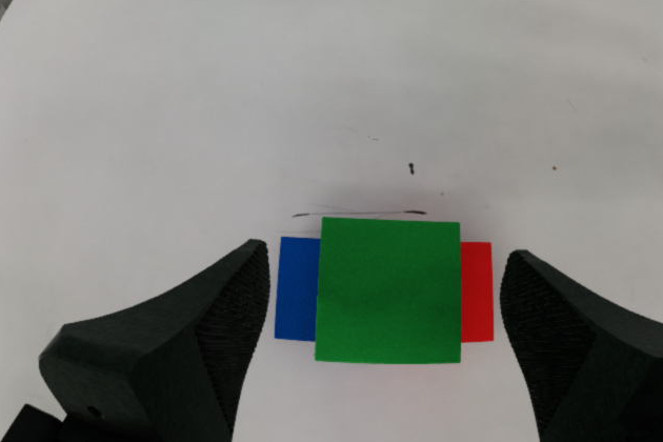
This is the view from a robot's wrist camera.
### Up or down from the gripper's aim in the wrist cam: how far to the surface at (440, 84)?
Up by 3.7 centimeters.

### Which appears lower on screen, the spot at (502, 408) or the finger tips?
The spot at (502, 408).

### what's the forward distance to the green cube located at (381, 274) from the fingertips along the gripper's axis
1.0 centimeters.

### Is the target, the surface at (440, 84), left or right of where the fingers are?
Right.

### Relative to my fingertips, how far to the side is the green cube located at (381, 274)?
Left by 0.2 centimeters.

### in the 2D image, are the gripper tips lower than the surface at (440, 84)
Yes.

